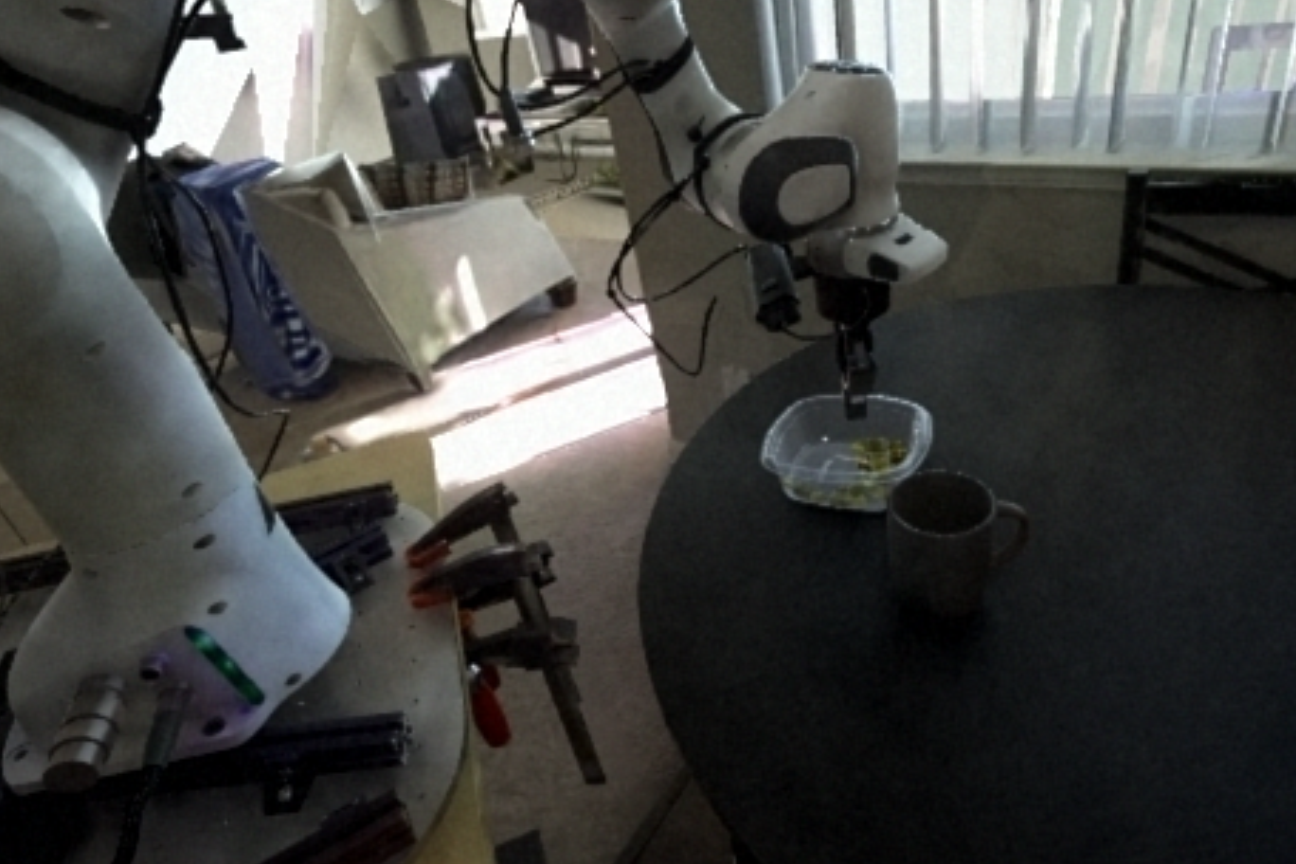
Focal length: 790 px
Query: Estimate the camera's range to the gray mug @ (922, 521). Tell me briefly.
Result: About 722 mm.
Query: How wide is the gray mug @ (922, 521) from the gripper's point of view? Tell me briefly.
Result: Around 106 mm, I'd say.
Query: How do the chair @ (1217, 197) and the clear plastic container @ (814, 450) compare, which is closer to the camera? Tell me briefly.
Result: Closer: the clear plastic container
